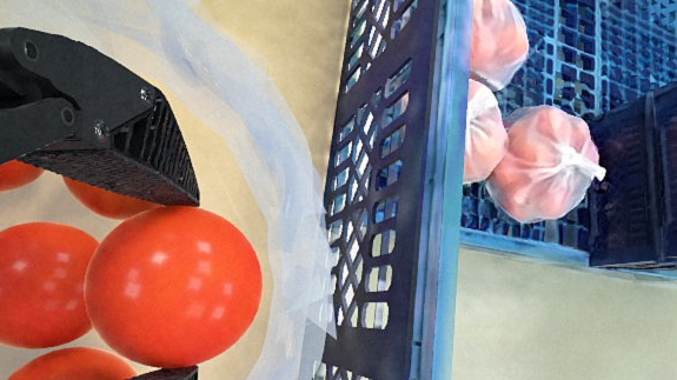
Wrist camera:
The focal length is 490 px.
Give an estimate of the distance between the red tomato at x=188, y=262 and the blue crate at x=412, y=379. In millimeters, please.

103 mm

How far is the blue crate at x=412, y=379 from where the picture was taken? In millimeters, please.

198 mm

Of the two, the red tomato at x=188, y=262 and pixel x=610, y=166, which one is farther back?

Pixel x=610, y=166

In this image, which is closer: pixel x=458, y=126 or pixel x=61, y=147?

Pixel x=61, y=147

